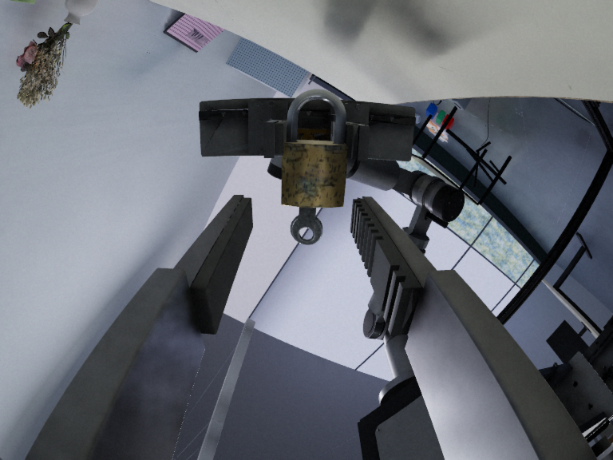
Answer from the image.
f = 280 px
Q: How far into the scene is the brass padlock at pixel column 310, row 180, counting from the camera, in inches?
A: Looks like 3.9 in.
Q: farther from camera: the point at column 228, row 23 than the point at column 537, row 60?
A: Yes
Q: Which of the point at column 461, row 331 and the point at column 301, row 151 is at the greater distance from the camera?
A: The point at column 301, row 151, I'd say.
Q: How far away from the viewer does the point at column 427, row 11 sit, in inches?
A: That's 5.7 in.
